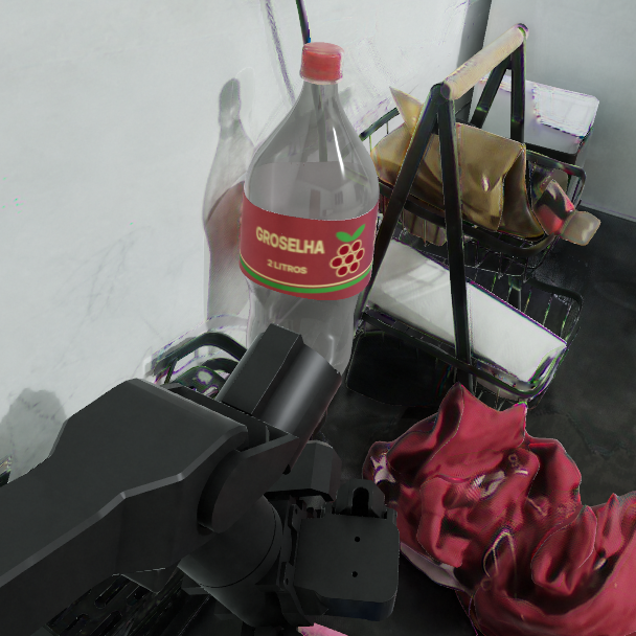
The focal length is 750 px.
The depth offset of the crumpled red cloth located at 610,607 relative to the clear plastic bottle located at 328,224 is -10.1 centimetres.
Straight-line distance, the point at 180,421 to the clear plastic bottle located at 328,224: 31.2 centimetres.
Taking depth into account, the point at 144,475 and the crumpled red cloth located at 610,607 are 36.1 centimetres apart.
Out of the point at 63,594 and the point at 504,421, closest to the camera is the point at 63,594.
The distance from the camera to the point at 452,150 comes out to 58.9 centimetres.
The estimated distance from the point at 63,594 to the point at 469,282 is 54.3 centimetres.
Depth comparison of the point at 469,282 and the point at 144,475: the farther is the point at 469,282.
